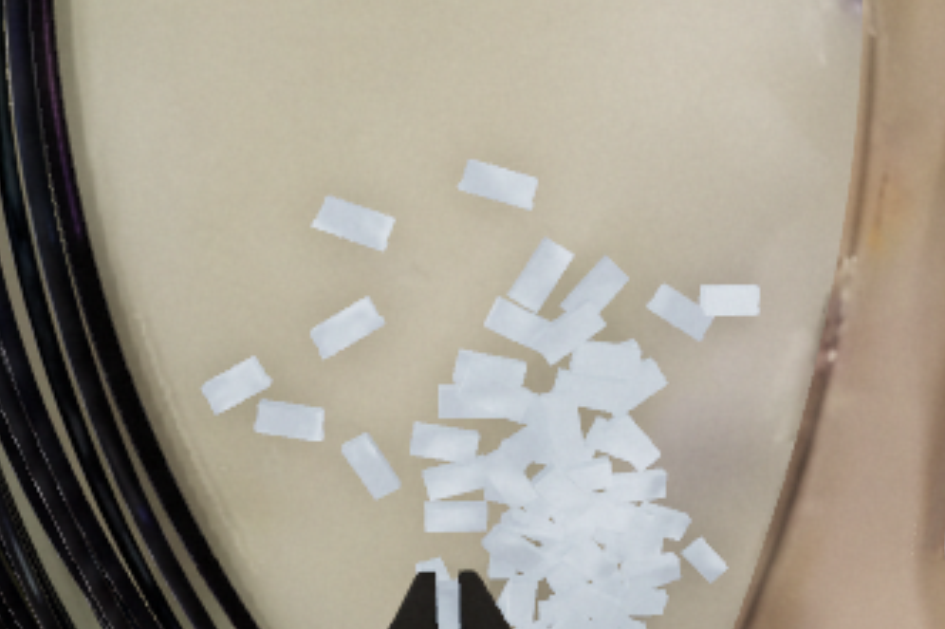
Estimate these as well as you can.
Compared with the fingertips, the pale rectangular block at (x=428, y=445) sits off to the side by 0.4 centimetres to the left.
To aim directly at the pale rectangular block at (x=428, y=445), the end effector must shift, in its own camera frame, up.
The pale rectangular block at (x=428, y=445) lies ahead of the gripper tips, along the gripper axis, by 3.0 centimetres.
